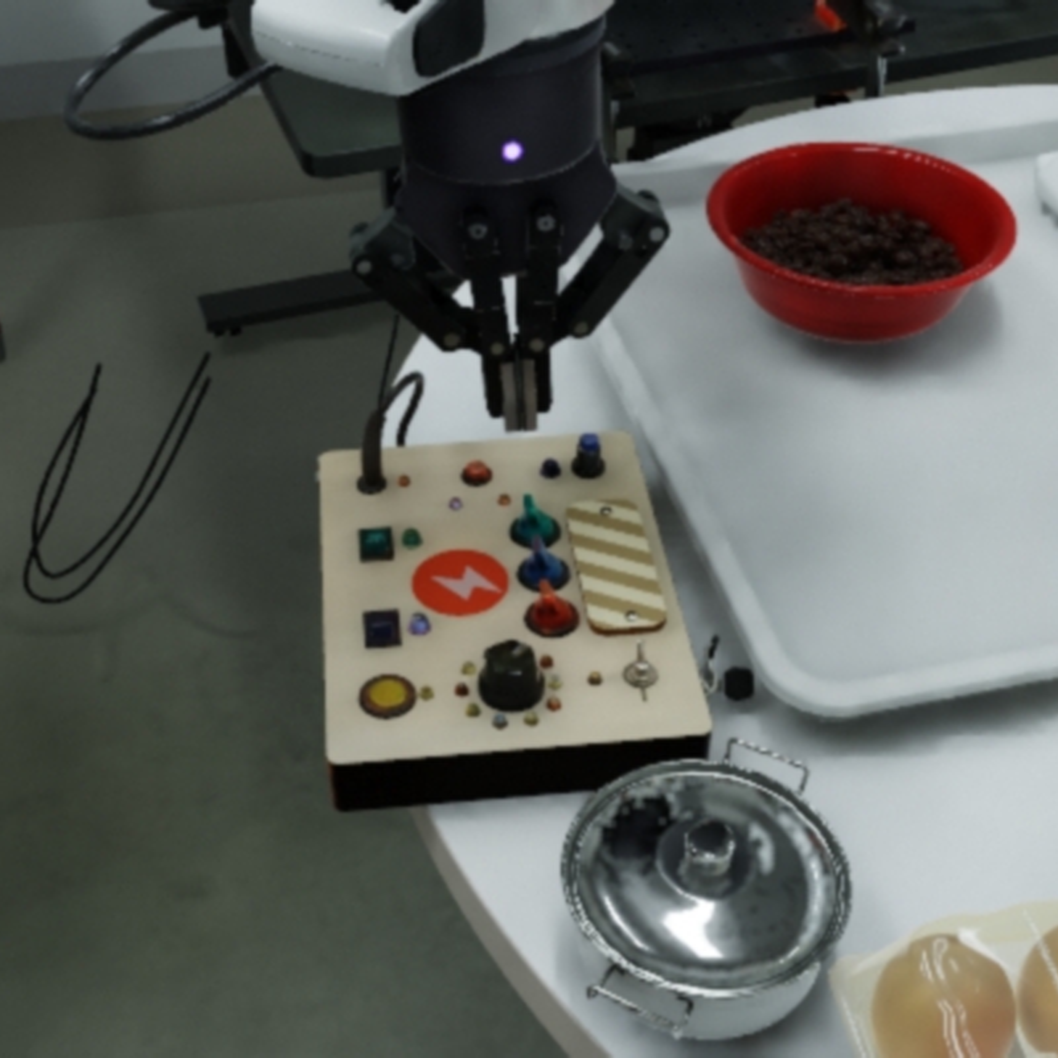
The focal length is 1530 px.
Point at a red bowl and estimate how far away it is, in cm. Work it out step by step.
Position in the image: (871, 321)
Edges: (724, 243), (1015, 243)
Span in pixels = 1015 - 724 = 291 px
Physical span ~ 15.0 cm
Distance from the camera = focal length * physical span / span in pixels = 1530 * 15.0 / 291 = 78.9 cm
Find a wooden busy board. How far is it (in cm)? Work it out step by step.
Position in the image: (450, 625)
Edges: (323, 632), (679, 607)
Span in pixels = sqrt((679 - 323)**2 + (632 - 607)**2) = 357 px
Physical span ~ 14.9 cm
Distance from the camera = focal length * physical span / span in pixels = 1530 * 14.9 / 357 = 63.9 cm
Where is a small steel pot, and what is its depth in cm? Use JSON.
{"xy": [689, 1022], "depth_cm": 51.1}
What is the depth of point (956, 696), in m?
0.629
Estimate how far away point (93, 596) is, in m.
1.773
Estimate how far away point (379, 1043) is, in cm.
133.4
